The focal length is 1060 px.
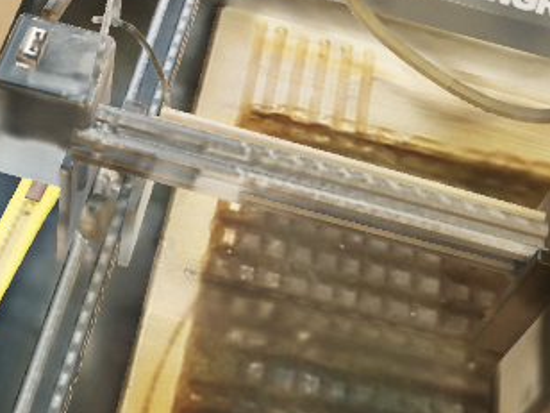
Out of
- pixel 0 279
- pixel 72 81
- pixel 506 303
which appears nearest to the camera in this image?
pixel 72 81

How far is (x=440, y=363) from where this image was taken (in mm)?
551

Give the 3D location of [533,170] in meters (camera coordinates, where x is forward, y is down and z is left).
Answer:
(0.631, -0.021, -0.153)

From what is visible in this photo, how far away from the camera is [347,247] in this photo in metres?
0.578

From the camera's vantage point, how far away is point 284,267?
0.564 m

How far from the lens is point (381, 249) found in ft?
1.907

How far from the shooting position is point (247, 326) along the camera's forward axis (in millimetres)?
541

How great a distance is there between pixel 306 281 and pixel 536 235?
14.2 centimetres

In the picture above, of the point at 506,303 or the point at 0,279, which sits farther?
the point at 0,279

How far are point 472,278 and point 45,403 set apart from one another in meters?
0.250

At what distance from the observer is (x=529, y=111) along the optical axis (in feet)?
1.664

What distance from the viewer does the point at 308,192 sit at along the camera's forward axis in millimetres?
447

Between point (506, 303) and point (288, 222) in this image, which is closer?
point (506, 303)

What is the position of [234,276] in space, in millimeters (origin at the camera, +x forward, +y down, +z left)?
(555, 36, 21)

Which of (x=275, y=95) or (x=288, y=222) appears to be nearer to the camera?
(x=288, y=222)

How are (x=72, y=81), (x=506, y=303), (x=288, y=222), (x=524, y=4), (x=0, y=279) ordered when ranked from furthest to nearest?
(x=524, y=4) > (x=288, y=222) > (x=0, y=279) > (x=506, y=303) > (x=72, y=81)

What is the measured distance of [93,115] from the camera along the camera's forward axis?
44.5 centimetres

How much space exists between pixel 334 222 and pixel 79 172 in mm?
116

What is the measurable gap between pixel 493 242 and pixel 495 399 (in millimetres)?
88

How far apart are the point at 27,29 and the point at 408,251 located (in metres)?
0.249

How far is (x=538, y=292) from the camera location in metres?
0.453

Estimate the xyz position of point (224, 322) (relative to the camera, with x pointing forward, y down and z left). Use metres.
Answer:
(0.540, 0.059, 0.026)

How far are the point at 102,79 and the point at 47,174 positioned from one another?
59 mm
